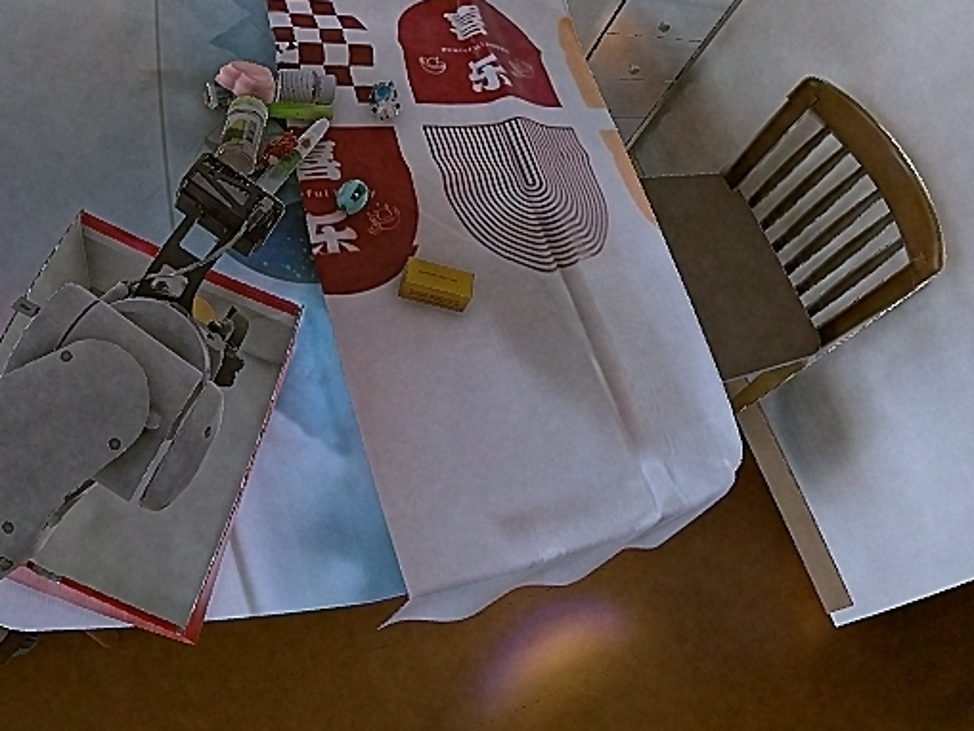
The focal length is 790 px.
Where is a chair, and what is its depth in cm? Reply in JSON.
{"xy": [752, 316], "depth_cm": 144.6}
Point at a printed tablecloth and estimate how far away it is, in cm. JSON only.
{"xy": [571, 287], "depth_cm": 85.6}
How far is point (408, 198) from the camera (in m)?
0.82
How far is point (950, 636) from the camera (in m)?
1.82
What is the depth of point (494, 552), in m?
0.67
